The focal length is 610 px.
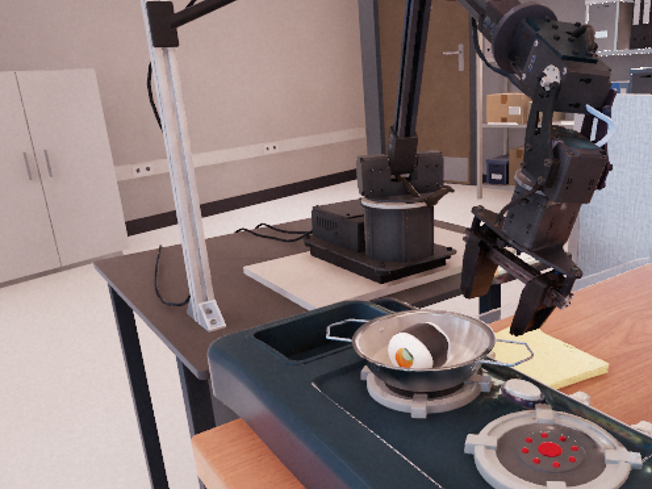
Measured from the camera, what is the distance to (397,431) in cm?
35.9

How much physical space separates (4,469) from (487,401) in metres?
1.710

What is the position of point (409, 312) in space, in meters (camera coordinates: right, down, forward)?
(0.063, 0.051, 0.449)

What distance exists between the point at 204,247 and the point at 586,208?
0.645 m

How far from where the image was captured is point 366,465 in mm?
324

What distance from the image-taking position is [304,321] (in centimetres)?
53.6

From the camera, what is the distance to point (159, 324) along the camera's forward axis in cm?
69.3

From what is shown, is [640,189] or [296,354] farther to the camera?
[640,189]

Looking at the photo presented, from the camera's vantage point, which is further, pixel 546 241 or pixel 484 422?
pixel 546 241

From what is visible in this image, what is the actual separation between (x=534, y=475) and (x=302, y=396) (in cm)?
16.2

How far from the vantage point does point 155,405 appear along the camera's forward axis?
1.955 metres

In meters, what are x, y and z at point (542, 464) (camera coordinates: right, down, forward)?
(0.114, 0.117, 0.305)

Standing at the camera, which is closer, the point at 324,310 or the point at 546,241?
the point at 546,241

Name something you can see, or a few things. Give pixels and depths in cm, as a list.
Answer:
- silver metal bowl (468, 335): 42.7 cm

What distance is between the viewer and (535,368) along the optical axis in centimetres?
48.0

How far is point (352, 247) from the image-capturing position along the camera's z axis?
780 mm

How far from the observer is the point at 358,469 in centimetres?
32.2

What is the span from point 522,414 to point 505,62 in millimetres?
242
